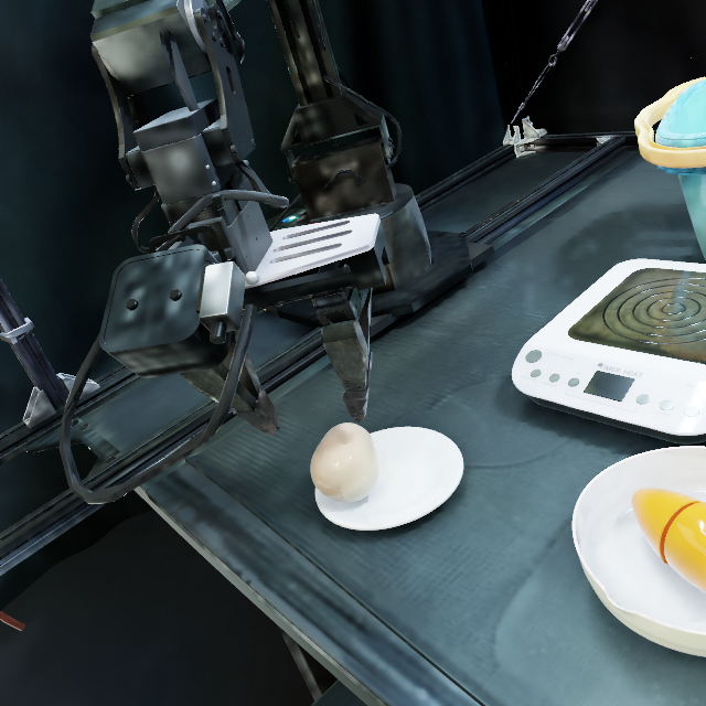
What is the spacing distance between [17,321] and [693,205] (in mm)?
587

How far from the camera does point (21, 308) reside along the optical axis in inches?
25.96

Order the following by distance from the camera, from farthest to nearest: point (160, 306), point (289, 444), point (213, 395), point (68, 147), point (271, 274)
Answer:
point (68, 147) > point (289, 444) > point (213, 395) > point (271, 274) > point (160, 306)

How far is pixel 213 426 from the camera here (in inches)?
10.34

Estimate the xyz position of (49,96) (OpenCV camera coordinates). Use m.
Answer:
(-0.276, -0.233, 0.623)

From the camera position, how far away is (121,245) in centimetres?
69.9

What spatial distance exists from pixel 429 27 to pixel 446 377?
1.803 feet

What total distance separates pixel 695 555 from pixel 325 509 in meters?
0.215

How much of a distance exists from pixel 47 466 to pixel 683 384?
60.3 cm

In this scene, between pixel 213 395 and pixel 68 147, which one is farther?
pixel 68 147

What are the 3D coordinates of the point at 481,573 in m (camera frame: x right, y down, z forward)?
(0.070, 0.120, 0.373)

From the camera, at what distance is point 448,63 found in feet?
3.009

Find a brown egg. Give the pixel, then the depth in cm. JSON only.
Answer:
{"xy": [339, 451], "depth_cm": 42.8}

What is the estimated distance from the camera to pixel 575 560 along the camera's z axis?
14.27 inches

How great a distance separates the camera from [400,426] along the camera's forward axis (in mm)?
513

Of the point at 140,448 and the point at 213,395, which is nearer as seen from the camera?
the point at 213,395

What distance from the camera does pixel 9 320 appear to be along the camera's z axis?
0.629 metres

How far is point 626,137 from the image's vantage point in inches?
35.26
